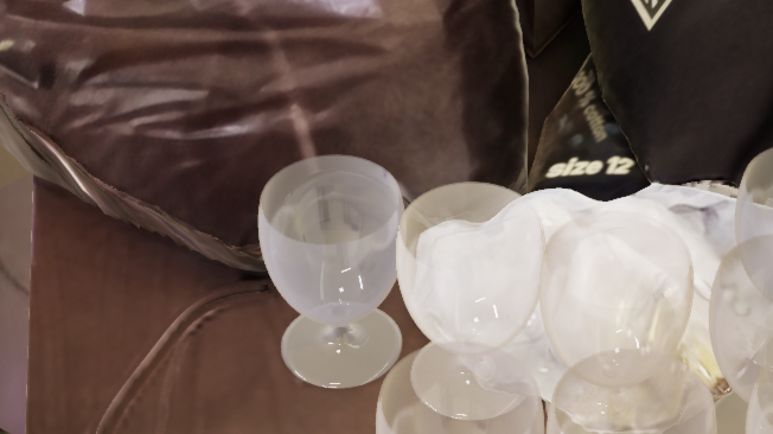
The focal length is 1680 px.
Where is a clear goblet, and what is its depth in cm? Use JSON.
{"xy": [320, 249], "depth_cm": 83.2}
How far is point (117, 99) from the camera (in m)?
0.90
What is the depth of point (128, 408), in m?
0.89
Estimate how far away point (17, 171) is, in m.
2.27
